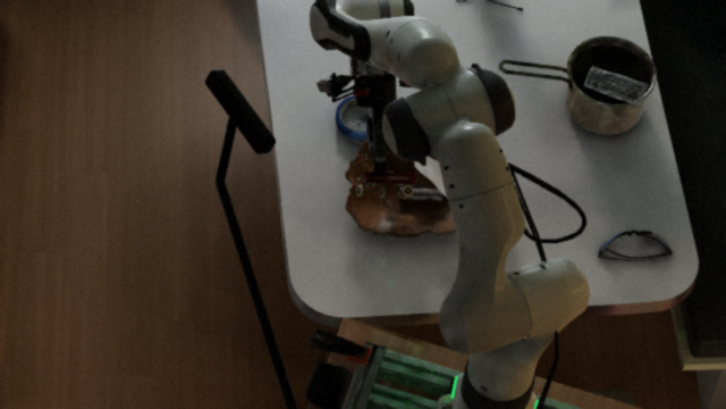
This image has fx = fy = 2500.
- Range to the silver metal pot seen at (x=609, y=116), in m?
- 4.69 m
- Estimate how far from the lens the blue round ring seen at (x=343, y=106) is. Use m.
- 4.70 m
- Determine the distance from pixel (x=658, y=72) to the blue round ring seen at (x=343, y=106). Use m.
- 0.77 m
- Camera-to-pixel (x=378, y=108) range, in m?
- 4.46 m
